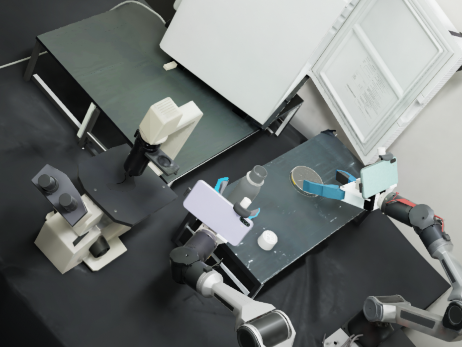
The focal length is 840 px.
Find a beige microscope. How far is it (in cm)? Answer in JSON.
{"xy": [74, 233], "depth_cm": 185.8}
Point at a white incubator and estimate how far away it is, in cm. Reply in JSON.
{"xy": [305, 31], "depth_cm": 198.3}
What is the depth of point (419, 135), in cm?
231.9
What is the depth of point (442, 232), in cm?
192.6
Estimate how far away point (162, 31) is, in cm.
232.7
